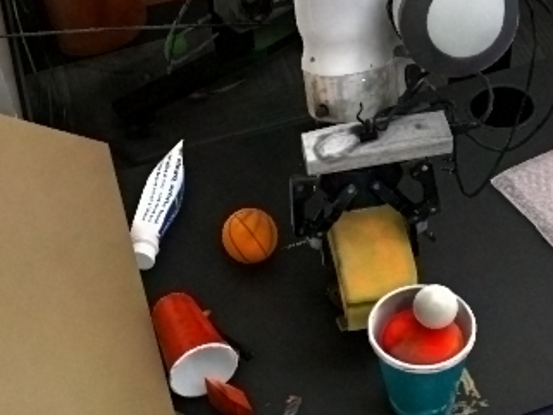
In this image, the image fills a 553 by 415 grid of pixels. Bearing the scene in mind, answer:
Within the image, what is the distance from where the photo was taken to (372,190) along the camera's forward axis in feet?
3.849

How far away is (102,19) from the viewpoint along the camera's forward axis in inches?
106.74

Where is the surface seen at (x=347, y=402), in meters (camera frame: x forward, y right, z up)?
(1.162, 0.070, -0.193)

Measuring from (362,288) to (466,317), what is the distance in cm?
12.1

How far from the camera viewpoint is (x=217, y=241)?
132.5 centimetres

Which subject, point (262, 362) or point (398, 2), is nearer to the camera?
point (398, 2)

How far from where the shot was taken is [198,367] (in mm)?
1199

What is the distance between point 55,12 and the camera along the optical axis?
8.839 feet

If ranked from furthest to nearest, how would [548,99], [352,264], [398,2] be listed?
[548,99], [352,264], [398,2]

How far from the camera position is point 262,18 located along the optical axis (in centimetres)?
173.4

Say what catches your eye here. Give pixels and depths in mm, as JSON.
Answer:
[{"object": "white tube", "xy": [147, 219], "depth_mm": 1312}, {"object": "small orange basketball", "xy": [248, 231], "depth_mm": 1256}, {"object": "teal cup", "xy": [417, 400], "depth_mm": 1089}, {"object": "red cup", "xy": [209, 350], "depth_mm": 1204}]

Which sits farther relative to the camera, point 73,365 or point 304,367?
point 304,367

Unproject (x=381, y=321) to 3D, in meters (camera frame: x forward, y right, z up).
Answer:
(1.099, 0.098, -0.106)

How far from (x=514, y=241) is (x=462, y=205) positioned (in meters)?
0.076

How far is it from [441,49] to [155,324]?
1.352 feet

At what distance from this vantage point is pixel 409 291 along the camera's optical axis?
109.8cm

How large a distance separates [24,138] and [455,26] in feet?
1.726

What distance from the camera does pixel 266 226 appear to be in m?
1.264
